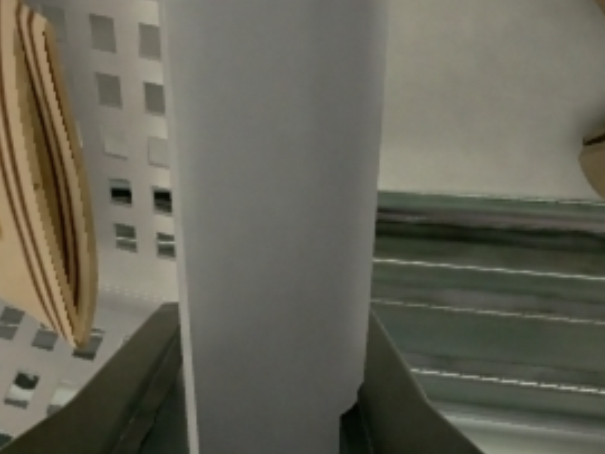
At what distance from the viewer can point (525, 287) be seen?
1.105 feet

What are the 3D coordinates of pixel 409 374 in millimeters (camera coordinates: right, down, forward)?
(11, 15, 116)

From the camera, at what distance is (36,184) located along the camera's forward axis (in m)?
0.219

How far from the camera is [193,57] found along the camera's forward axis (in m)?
0.082

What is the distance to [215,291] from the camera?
0.327 ft

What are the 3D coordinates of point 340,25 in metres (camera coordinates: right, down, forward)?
(0.003, -0.014, 0.078)

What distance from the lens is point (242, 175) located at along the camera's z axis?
8.9 cm

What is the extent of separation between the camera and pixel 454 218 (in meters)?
0.342

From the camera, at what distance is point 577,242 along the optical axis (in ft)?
1.142

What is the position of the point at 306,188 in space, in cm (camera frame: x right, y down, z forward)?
(0.0, -0.3, 8.8)

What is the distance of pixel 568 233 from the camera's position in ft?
1.128

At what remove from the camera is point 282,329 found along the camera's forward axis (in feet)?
0.330

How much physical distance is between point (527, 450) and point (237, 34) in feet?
1.063
